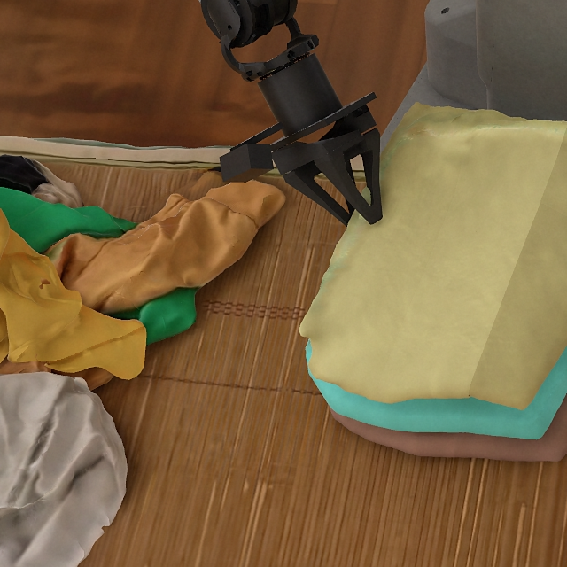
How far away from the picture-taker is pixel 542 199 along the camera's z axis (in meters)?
1.983

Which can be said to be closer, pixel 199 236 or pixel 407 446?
pixel 407 446

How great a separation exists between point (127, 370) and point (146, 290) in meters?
0.078

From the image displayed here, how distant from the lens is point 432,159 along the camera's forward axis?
2.028 m

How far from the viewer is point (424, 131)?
2039 millimetres

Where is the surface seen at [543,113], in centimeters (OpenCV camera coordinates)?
(25.4, -16.6, 225.2)

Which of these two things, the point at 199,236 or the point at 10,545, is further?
the point at 199,236

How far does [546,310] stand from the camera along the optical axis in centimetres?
194.3

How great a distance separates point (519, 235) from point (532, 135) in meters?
0.103

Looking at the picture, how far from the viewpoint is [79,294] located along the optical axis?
208.1 cm

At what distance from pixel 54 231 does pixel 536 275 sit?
459mm

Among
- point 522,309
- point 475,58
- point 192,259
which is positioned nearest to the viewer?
point 522,309

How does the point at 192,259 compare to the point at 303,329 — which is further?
the point at 192,259

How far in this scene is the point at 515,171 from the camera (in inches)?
79.08

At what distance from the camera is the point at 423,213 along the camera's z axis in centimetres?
200.5

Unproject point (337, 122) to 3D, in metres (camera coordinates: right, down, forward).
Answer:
(0.047, -0.142, 2.030)

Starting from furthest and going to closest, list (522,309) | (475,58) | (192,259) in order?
1. (475,58)
2. (192,259)
3. (522,309)

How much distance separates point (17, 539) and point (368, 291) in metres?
0.371

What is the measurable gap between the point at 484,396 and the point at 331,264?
0.186 metres

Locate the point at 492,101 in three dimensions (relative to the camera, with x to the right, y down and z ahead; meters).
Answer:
(0.206, -0.180, 2.274)

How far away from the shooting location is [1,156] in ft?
7.281

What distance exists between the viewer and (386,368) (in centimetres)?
192.5

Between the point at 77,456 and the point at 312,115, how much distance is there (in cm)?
35.8
